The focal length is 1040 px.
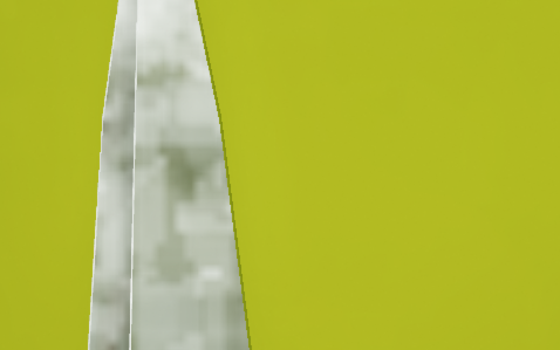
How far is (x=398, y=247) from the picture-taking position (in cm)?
9.6

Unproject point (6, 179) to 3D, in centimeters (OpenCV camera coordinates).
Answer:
(-2.5, 0.0, 9.6)

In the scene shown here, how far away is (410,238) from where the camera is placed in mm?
96

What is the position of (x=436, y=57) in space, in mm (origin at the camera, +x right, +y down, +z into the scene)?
(14, -11, 93)

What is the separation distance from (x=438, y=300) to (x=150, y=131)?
0.031 metres

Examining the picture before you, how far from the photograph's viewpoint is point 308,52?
93 mm

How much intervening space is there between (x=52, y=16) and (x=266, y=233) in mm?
27

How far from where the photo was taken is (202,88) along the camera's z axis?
0.290 feet

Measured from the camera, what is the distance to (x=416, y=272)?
0.096 metres

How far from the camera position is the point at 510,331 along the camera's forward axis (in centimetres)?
9.7

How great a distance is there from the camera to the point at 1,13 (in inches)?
3.67

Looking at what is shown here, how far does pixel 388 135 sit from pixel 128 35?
0.025 meters

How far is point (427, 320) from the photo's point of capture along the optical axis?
0.319 ft

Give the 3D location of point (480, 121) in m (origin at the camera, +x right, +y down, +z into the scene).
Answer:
(0.018, -0.005, 0.094)

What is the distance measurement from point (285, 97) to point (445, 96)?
1.4cm

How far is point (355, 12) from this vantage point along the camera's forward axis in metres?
0.092

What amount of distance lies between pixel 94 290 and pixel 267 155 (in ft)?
0.064
